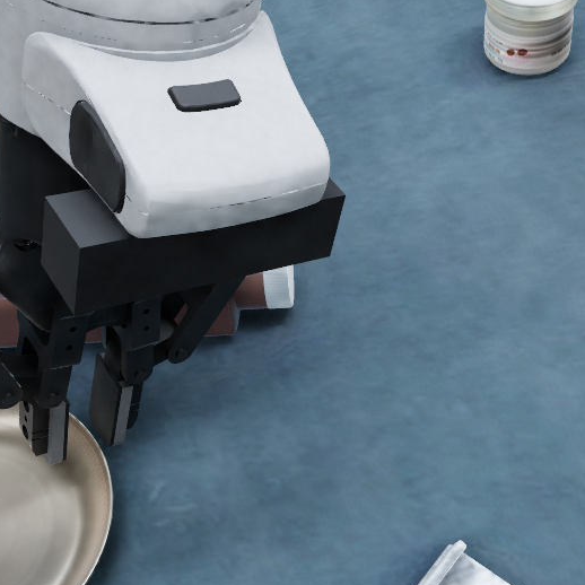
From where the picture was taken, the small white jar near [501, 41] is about 66 cm away.
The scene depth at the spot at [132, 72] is 34 cm.
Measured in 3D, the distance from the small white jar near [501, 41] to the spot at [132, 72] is 36 cm.
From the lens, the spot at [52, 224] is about 35 cm away.
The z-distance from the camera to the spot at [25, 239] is 41 cm.
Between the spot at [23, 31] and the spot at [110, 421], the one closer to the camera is the spot at [23, 31].
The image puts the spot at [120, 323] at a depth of 46 cm.
